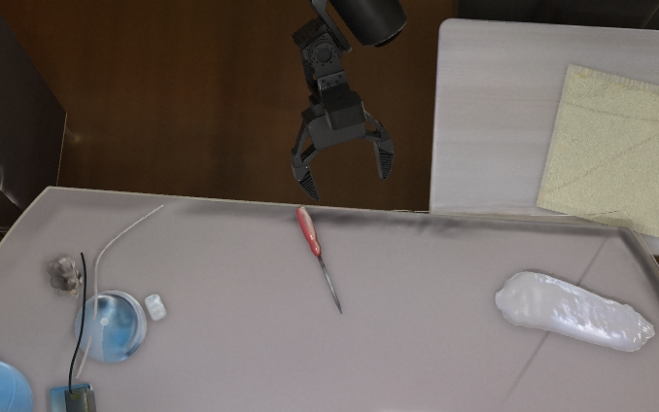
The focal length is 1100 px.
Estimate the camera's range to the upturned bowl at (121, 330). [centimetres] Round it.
161 cm
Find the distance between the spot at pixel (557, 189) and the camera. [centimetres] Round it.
179 cm
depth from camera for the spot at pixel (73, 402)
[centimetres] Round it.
153 cm
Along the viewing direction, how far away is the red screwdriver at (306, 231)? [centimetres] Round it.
168 cm
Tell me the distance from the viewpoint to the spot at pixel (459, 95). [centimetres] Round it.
184 cm
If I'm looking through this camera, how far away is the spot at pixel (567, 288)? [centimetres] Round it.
163 cm
